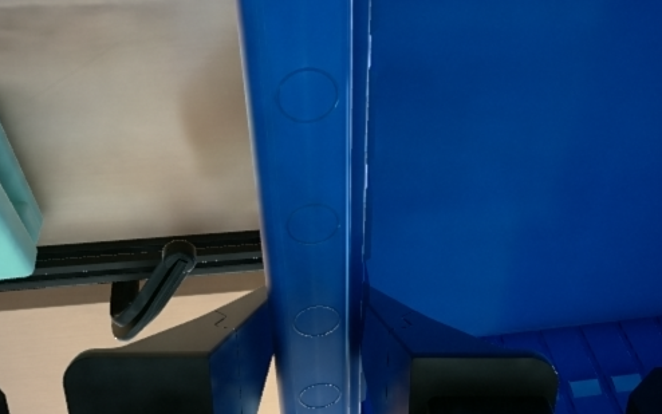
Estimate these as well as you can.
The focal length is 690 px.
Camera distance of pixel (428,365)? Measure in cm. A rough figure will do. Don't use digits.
Thirteen centimetres
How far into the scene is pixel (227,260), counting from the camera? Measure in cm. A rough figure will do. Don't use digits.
Forty-six centimetres
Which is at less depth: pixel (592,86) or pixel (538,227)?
Pixel (592,86)
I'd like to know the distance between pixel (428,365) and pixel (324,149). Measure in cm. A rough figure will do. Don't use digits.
Five centimetres
